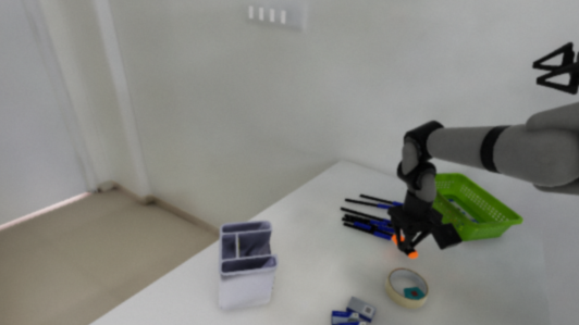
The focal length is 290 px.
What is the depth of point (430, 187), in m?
0.537
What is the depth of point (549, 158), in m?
0.304
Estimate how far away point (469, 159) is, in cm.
40.9
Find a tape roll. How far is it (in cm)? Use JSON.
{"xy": [402, 286], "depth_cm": 59.8}
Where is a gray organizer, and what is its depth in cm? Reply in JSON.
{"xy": [248, 265], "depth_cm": 52.7}
